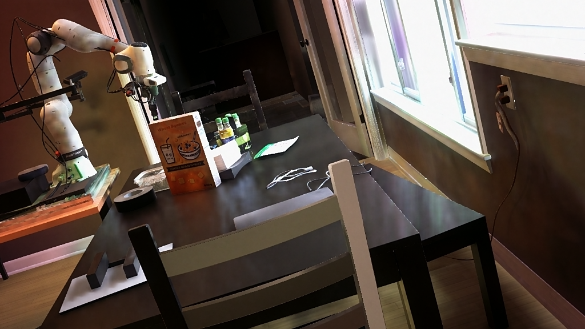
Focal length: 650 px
distance from camera to the spot at pixel (x=279, y=211)?
[1] 188 cm
[2] 92 cm
[1] 188 cm
Tell me how far into the scene the white board @ (x=84, y=287) sits, measured from the camera.
[1] 359 cm
[2] 725 cm
[3] 178 cm
[3] 178 cm
Distance, the cereal box @ (x=177, y=135) to the black wooden chair @ (x=253, y=95)?
[1] 778 cm
[2] 377 cm
[3] 182 cm
[4] 88 cm
[4] 88 cm
So is the black wooden chair @ (x=253, y=95) further from the camera than 100 cm, would you say?
[1] Yes
[2] No
[1] Yes
The cereal box @ (x=177, y=135) — depth?
[1] 944 cm
[2] 1876 cm
[3] 239 cm
[4] 475 cm
[3] 239 cm
how far away is the spot at pixel (x=151, y=57) from the camera in this shot
[1] 128 cm
[2] 620 cm
[3] 58 cm
[4] 282 cm
[4] 282 cm
What's the distance from my viewpoint to the spot at pixel (x=187, y=135)?
[1] 349 cm
[2] 512 cm
[3] 238 cm
[3] 238 cm
The spot at pixel (x=433, y=244) vs the spot at pixel (x=211, y=321): is the first one nearer the camera?
[1] Yes
[2] No
[2] No
